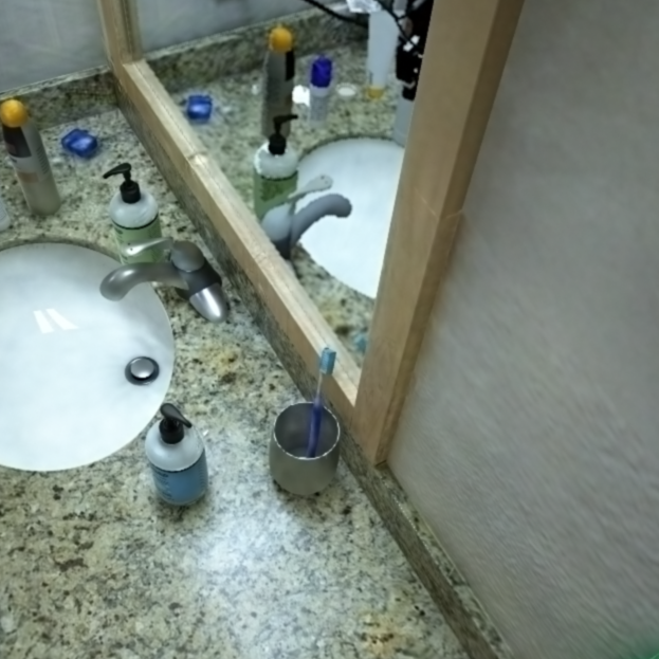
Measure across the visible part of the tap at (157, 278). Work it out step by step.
Physical size ≈ 16.2 cm
Endpoints: (114, 269), (223, 292)
Size in the image = √((223 − 114)² + (292 − 269)²) = 111 px
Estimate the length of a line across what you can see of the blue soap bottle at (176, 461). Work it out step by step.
Physical size ≈ 6.6 cm
Endpoints: (149, 465), (206, 457)
Size in the image = √((206 − 149)² + (465 − 457)²) = 58 px
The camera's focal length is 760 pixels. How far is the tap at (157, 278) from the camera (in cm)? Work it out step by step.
Distance from the camera = focal length × physical size ÷ size in the image = 760 × 16.2 ÷ 111 = 110.9 cm
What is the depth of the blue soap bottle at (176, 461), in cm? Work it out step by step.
Distance from the camera = focal length × physical size ÷ size in the image = 760 × 6.6 ÷ 58 = 86.5 cm
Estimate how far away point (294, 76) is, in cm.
72.8
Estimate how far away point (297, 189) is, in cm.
82.7
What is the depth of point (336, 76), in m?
0.656
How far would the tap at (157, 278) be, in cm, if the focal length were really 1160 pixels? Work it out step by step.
Distance from the camera = focal length × physical size ÷ size in the image = 1160 × 16.2 ÷ 111 = 169.3 cm
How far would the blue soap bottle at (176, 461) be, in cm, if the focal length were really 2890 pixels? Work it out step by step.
Distance from the camera = focal length × physical size ÷ size in the image = 2890 × 6.6 ÷ 58 = 328.9 cm
